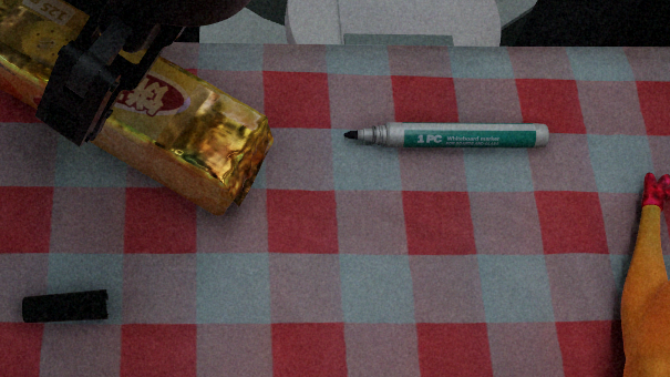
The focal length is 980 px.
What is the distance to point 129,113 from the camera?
1.728 feet

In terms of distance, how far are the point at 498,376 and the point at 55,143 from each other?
0.932 ft

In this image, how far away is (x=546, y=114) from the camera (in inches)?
24.46

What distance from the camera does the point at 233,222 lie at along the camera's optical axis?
558mm

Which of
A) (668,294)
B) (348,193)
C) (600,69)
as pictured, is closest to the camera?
(668,294)

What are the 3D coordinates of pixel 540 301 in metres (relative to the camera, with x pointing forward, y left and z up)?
(0.568, -0.118, -0.065)

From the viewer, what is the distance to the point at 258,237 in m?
0.556

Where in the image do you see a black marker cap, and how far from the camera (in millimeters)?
(51,309), 512 millimeters

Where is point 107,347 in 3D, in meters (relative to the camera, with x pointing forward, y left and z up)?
(0.518, 0.120, -0.084)

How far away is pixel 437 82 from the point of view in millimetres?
621

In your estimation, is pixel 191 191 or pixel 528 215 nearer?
pixel 191 191

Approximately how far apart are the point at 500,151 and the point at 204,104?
18.8 cm

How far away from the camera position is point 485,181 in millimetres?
595

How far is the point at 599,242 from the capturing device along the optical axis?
586 mm

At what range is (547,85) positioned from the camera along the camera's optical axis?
631 millimetres

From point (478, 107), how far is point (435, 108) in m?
0.028

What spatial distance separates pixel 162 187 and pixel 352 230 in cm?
11.3

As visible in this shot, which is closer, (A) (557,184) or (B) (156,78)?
(B) (156,78)
